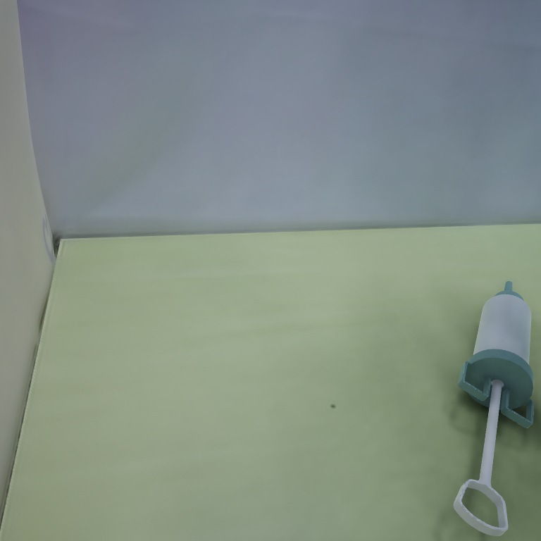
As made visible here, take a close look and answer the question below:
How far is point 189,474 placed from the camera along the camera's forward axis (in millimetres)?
372

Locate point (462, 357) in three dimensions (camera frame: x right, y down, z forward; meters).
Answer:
(0.172, 0.078, 0.488)

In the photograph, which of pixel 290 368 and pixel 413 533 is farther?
pixel 290 368

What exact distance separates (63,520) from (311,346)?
238mm

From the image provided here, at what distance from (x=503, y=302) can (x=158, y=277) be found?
0.330m

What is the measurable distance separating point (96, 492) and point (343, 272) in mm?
330

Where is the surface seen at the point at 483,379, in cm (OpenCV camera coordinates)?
(16.8, 8.6, 42.9)

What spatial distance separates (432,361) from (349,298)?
0.105 m

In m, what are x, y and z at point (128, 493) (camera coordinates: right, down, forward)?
(-0.093, 0.146, 0.357)

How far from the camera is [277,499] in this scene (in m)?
0.362

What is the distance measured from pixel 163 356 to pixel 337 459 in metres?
0.167

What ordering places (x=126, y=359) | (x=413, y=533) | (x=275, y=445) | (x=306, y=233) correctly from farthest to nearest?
(x=306, y=233) > (x=126, y=359) > (x=275, y=445) > (x=413, y=533)

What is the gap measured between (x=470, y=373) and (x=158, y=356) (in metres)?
0.255

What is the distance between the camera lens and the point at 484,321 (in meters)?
0.480

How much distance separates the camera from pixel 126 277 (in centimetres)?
54.7

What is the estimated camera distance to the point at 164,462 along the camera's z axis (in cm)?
37.8

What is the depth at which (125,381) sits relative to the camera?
1.427 ft

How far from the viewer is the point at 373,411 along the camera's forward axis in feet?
1.408

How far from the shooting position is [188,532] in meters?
0.338

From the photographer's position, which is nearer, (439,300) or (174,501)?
(174,501)

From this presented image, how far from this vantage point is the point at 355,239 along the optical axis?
64.1 centimetres

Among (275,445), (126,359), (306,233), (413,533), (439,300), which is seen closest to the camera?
(413,533)

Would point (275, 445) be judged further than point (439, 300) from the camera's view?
No
